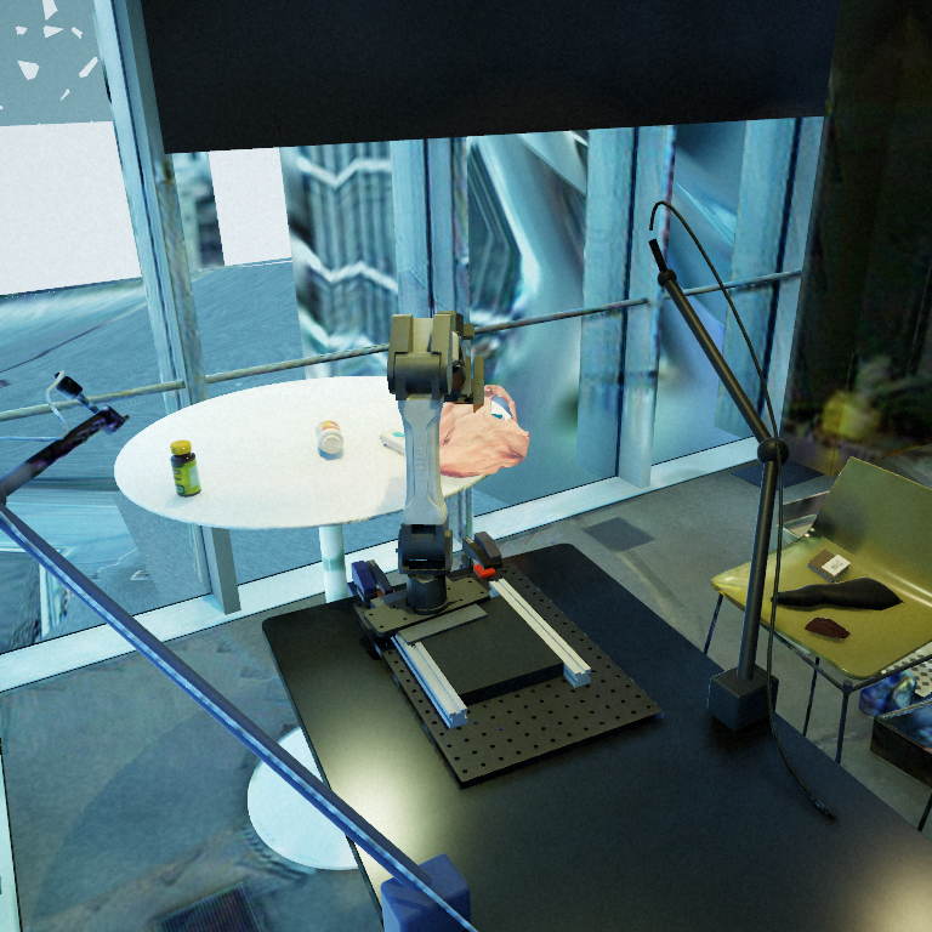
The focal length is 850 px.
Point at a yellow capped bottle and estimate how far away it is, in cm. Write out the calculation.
Position in the image: (189, 467)
Endpoints: (182, 454), (190, 497)
Apparent span = sqrt((190 - 182)^2 + (497 - 454)^2) = 44 px
Actual span: about 9.0 cm
Depth = focal length * actual span / apparent span = 850 * 9.0 / 44 = 173.9 cm
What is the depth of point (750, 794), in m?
1.049
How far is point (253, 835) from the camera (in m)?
2.263
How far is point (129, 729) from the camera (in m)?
2.643
